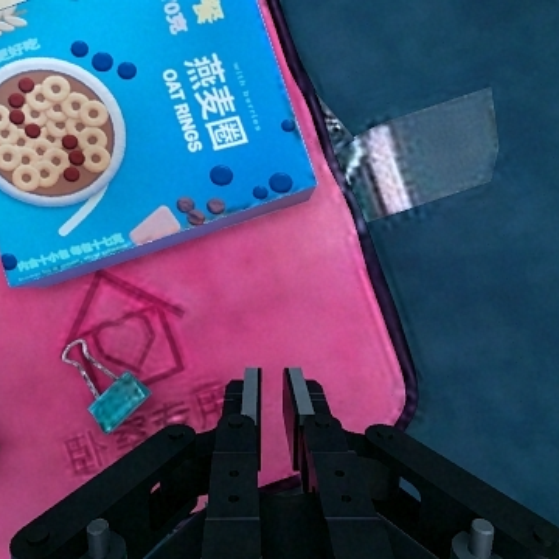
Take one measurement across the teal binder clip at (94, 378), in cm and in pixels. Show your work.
Actual span ≈ 5.5 cm
Edges: (65, 349), (130, 414)
Apparent span = √((130 - 65)² + (414 - 349)²) = 92 px
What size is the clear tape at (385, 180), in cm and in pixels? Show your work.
Actual span ≈ 9.2 cm
Edges: (348, 181), (496, 132)
Apparent span = √((496 - 348)² + (181 - 132)²) = 156 px
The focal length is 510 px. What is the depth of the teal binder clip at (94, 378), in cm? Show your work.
Depth = focal length × actual span / apparent span = 510 × 5.5 / 92 = 30.5 cm
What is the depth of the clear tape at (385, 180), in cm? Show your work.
Depth = focal length × actual span / apparent span = 510 × 9.2 / 156 = 30.1 cm
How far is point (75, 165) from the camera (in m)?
0.256
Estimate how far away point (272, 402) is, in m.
0.292
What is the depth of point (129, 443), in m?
0.293
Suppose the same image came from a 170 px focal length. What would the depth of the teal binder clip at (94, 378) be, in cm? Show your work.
Depth = focal length × actual span / apparent span = 170 × 5.5 / 92 = 10.2 cm
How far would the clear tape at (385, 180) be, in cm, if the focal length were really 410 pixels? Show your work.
Depth = focal length × actual span / apparent span = 410 × 9.2 / 156 = 24.2 cm
